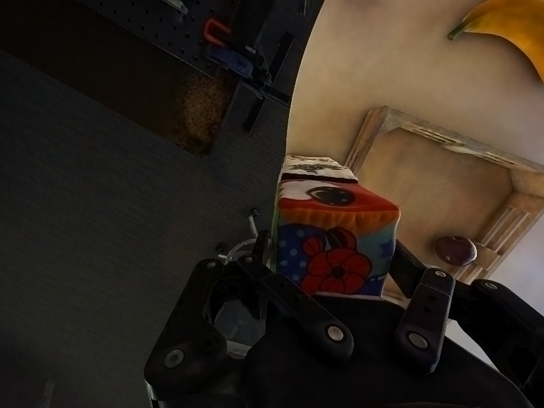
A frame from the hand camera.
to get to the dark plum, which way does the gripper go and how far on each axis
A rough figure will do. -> Right 25 cm, down 10 cm, forward 16 cm
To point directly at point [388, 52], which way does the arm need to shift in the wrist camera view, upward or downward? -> Up
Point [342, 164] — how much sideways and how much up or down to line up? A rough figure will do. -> Right 6 cm, up 3 cm
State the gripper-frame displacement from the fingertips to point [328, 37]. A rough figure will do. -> Right 2 cm, up 21 cm, forward 21 cm
